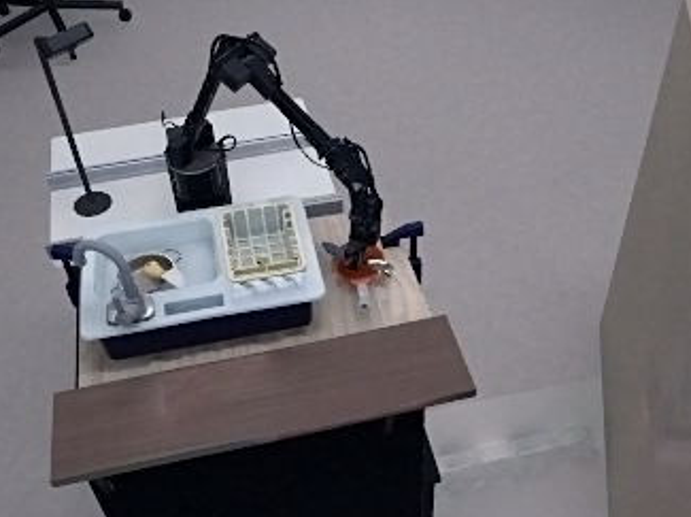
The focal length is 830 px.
(1) Is the toy sink near (237, 313) less than 0.9 m out from the lens?
a: Yes
b: No
Solution: b
(2) What depth would a depth sensor at the camera report for the spot at pixel (207, 269)?
a: 0.7 m
b: 3.0 m
c: 1.5 m
d: 6.3 m
Solution: c
(3) How far is the yellow dish rack near (241, 273) from where the picture was taken?
a: 0.9 m
b: 1.4 m
Solution: b
